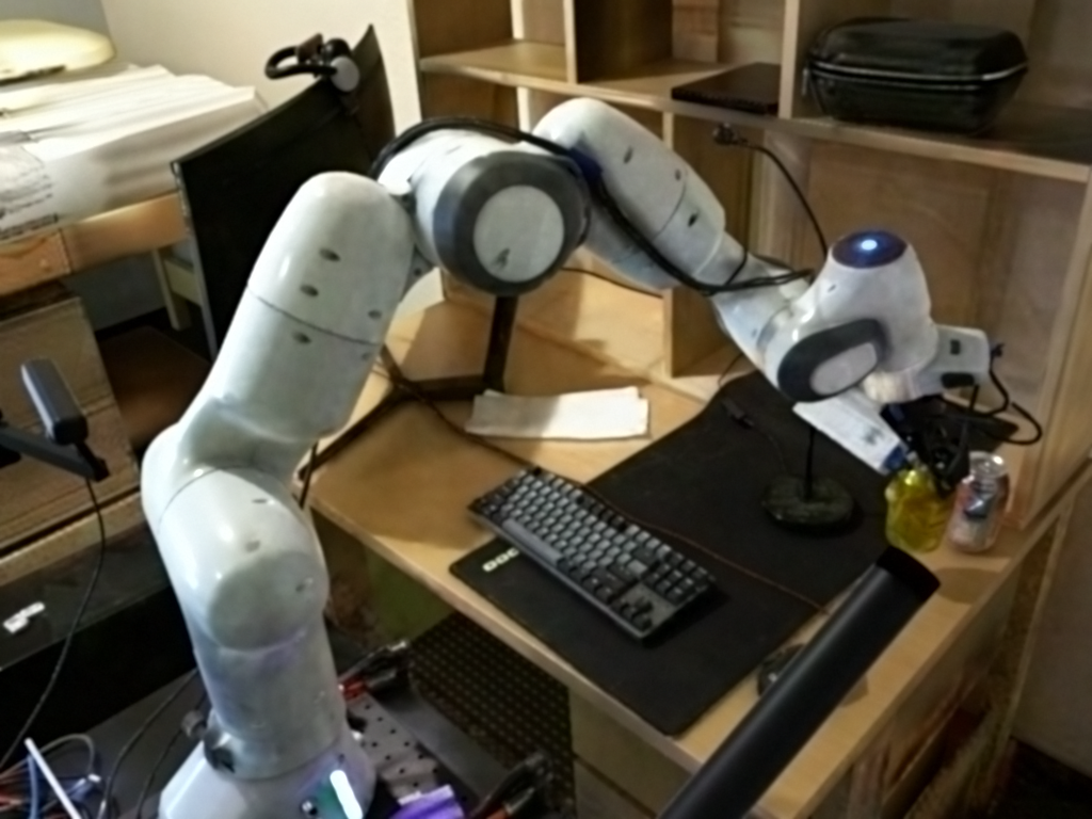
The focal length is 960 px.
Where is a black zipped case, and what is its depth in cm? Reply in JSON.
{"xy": [867, 86], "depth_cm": 118.7}
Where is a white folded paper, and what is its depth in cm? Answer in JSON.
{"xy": [608, 404], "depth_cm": 161.2}
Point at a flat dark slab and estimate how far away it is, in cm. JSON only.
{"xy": [755, 94], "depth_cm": 133.6}
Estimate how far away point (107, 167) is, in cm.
208.6
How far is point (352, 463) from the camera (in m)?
1.519
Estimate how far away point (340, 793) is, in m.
0.887
